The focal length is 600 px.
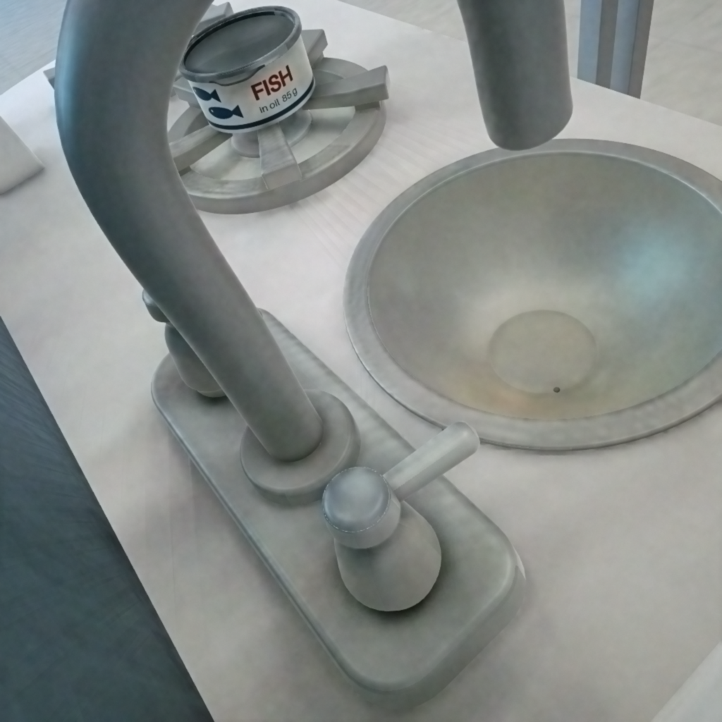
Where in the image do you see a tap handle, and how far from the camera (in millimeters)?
[402, 541], 143 millimeters

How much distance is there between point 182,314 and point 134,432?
12.4 centimetres

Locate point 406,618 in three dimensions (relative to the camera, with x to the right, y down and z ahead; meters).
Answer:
(0.012, 0.069, 0.161)

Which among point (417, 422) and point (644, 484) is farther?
point (417, 422)

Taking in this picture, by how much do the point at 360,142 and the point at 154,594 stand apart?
226 millimetres

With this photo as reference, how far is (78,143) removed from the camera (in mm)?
102

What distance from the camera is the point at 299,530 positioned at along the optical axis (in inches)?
7.23

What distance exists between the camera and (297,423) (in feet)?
0.58

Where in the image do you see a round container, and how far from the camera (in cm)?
(240,81), 28.3 cm

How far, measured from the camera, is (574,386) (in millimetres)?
272

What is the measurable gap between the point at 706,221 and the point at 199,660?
0.804ft

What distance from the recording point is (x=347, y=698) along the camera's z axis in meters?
0.17

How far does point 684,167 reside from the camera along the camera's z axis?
252mm

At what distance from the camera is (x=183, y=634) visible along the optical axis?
187mm

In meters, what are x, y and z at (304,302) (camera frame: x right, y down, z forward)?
(-0.024, -0.025, 0.260)

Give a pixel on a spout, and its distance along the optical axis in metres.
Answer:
(93,63), 0.093 metres

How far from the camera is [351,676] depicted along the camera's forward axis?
157mm

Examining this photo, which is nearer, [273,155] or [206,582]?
[206,582]

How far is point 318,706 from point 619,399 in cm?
16.6

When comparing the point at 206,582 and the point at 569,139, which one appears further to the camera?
the point at 569,139
